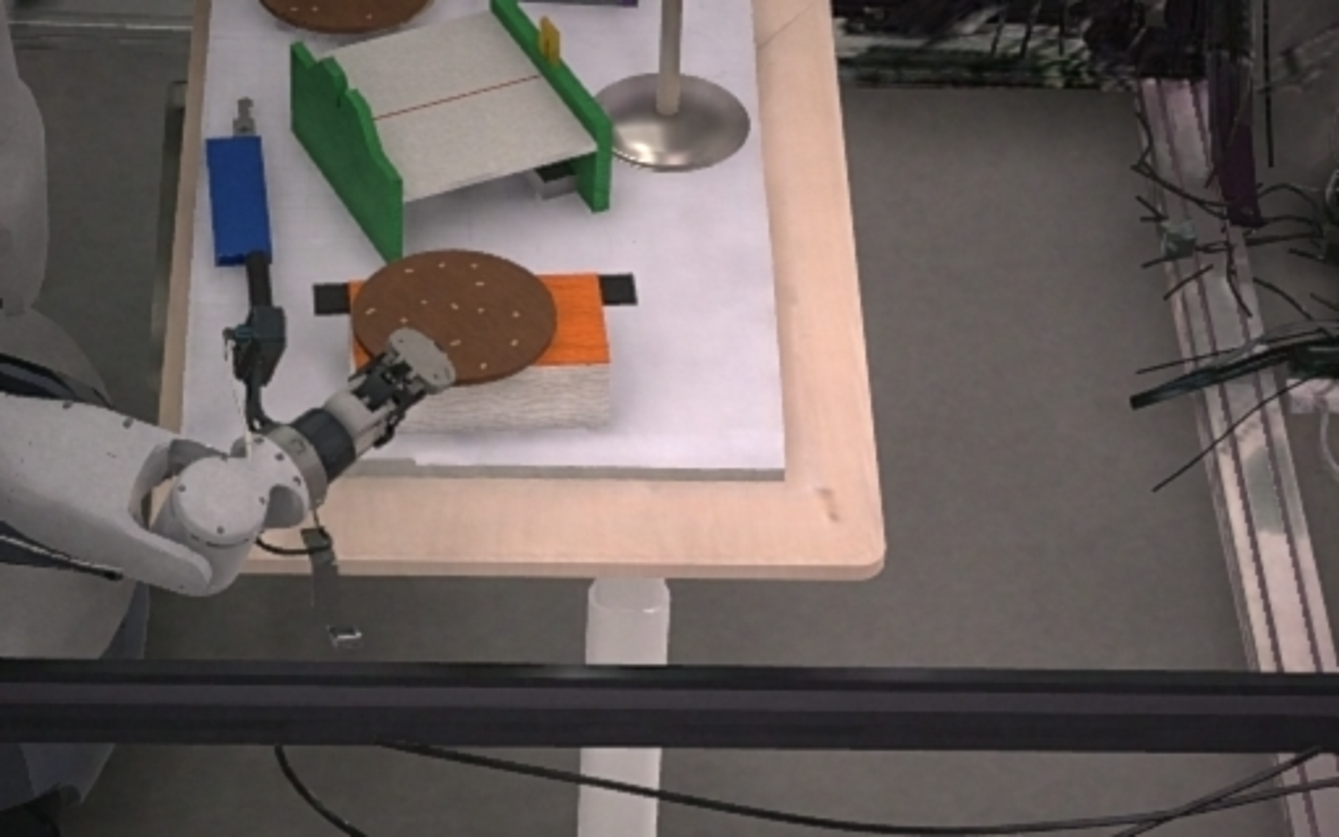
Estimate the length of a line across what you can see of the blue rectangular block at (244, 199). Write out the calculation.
Physical size ≈ 5.0 cm
Endpoints: (209, 203), (266, 198)
Size in pixels = √((266 − 209)² + (203 − 198)²) = 57 px
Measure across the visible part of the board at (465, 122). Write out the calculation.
Physical size ≈ 25.7 cm
Endpoints: (311, 160), (588, 93)
Size in pixels = √((588 − 311)² + (160 − 93)²) = 285 px
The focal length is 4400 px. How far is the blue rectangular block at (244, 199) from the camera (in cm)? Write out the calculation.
Distance from the camera = focal length × physical size / size in pixels = 4400 × 5.0 / 57 = 386.0 cm
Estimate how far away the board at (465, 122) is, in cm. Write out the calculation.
Distance from the camera = focal length × physical size / size in pixels = 4400 × 25.7 / 285 = 396.8 cm
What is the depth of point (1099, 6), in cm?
515.6
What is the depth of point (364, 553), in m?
3.566
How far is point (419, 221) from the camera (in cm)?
386.8
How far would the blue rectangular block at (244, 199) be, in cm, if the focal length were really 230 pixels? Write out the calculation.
Distance from the camera = focal length × physical size / size in pixels = 230 × 5.0 / 57 = 20.2 cm
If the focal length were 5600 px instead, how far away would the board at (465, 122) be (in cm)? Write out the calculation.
Distance from the camera = focal length × physical size / size in pixels = 5600 × 25.7 / 285 = 505.0 cm
